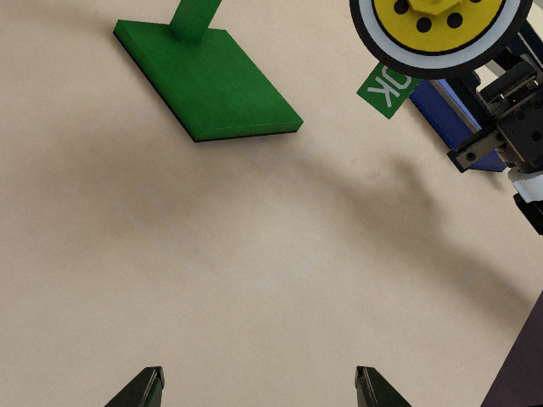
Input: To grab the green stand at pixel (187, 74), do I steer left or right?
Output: left
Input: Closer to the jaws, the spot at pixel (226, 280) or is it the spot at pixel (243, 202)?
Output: spot at pixel (226, 280)
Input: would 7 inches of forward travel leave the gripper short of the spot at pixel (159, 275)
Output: no
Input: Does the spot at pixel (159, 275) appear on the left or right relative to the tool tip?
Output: left
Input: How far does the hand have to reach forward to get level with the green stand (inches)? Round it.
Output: 10
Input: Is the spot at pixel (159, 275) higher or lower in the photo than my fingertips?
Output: higher
